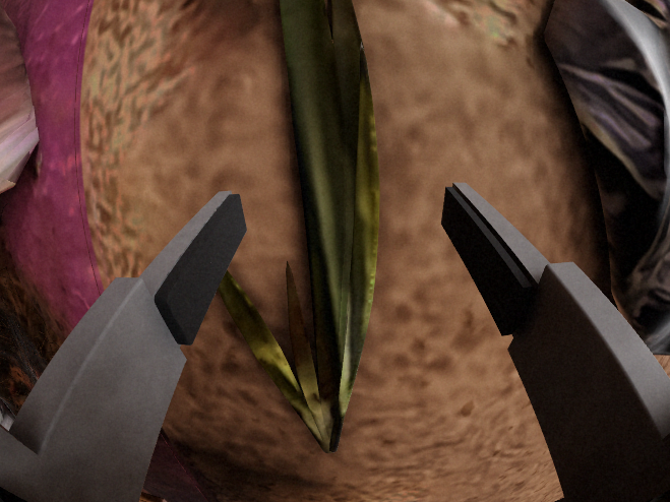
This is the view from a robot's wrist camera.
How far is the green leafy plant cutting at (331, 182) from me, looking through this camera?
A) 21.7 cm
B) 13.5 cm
B) 13.5 cm
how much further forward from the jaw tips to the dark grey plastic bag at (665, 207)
1.0 cm
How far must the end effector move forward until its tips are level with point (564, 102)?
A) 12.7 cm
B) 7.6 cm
B) 7.6 cm
